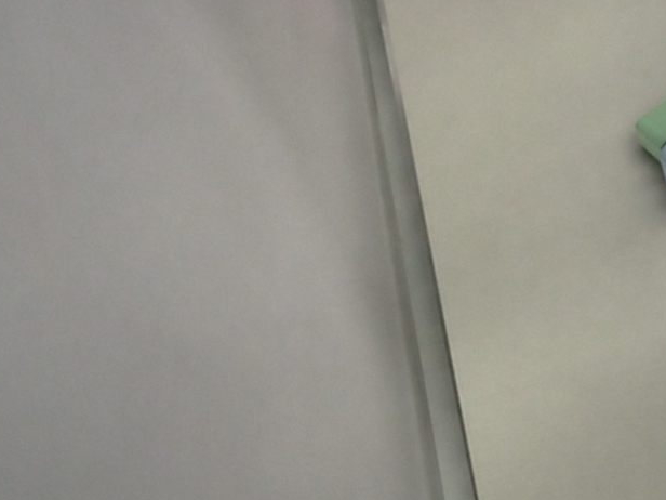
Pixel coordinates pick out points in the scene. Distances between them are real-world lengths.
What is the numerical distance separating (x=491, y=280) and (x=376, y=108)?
12.16 inches

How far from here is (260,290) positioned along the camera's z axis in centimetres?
36.6

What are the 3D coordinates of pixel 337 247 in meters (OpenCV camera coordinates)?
(0.004, -0.002, 0.488)

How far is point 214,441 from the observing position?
0.287 m

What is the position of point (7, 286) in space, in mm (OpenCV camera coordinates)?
(-99, 11, 225)

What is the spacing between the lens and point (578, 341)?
43.9cm

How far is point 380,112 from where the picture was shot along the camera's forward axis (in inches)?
29.17

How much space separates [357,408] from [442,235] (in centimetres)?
17.7

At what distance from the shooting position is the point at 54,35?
0.292 metres

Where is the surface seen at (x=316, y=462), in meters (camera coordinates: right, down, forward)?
(-0.008, 0.106, 0.352)

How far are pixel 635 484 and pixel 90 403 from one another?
298 mm

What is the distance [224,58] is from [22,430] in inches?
11.03

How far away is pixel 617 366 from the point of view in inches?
16.44

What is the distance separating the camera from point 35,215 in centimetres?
24.6

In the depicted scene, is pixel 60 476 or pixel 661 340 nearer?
pixel 60 476

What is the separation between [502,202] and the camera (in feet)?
1.729

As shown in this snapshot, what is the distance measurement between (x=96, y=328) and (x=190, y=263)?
72mm

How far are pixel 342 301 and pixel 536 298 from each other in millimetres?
135

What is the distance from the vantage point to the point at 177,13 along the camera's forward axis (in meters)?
0.399
